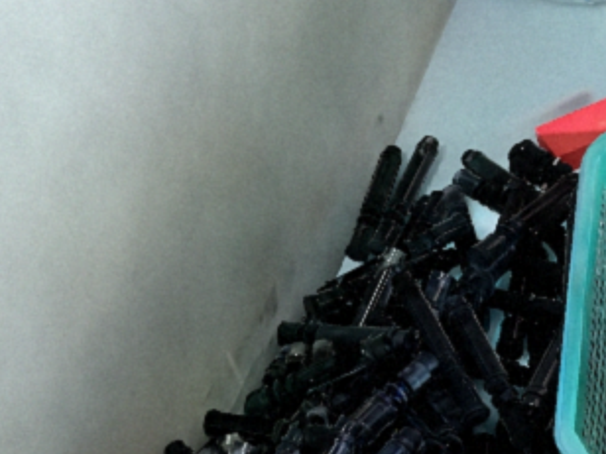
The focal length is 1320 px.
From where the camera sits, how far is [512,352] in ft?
3.70

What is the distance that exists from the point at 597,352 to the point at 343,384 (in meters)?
0.22

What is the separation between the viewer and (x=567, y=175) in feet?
3.93

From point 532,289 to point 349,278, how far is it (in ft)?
0.54

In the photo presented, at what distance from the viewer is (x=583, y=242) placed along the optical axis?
41.77 inches

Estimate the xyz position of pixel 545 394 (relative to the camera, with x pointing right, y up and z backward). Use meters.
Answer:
(0.185, -0.127, -1.009)

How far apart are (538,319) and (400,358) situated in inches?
4.87

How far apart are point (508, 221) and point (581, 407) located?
24.1 centimetres

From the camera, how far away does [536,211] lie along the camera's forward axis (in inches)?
45.79

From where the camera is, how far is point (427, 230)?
49.68 inches

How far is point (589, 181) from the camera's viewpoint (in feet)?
3.63

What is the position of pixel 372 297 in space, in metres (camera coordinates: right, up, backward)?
(0.061, -0.062, -1.152)

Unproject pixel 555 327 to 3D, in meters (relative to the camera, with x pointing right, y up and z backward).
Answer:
(0.212, -0.084, -1.110)

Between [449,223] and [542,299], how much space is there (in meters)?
0.13

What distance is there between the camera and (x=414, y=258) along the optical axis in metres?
1.20

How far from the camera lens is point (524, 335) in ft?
3.73

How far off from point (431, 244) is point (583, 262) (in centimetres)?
19.1

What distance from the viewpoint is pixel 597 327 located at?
40.57 inches
